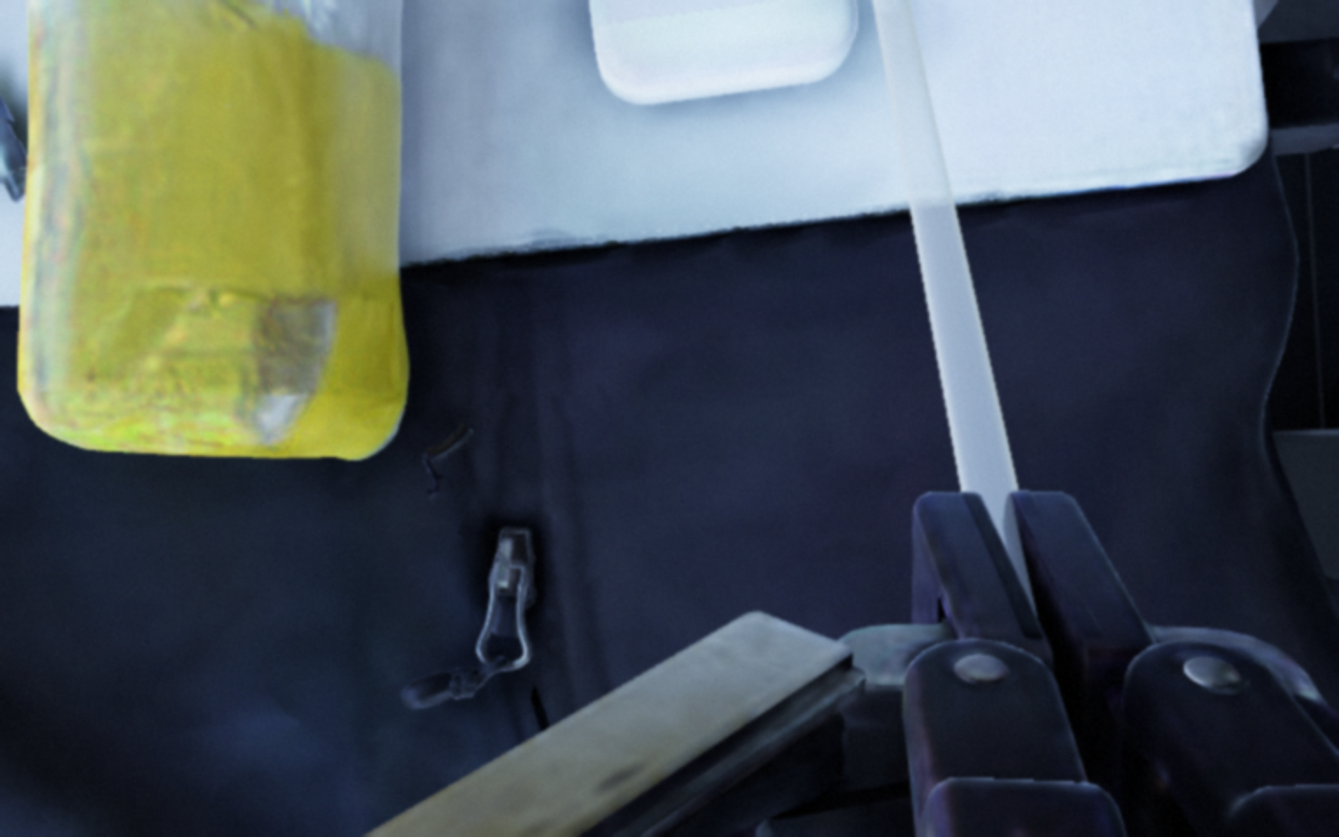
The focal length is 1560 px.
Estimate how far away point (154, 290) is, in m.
0.274
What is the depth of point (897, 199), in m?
0.327
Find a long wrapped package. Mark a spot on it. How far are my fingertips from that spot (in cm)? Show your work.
Where the fingertips would meet: at (983, 575), depth ≈ 16.9 cm
Long wrapped package: at (189, 293), depth ≈ 27.4 cm
Forward = object depth - fingertip depth = 27.4 - 16.9 = 10.5 cm
Right of the fingertips ≈ -11.9 cm
Down from the fingertips ≈ -3.9 cm
Distance = √(forward² + right² + down²) = √(10.5² + (-11.9)² + (-3.9)²) = 16.3 cm
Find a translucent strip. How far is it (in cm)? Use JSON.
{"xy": [952, 281], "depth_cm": 19.2}
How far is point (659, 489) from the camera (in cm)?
33.2
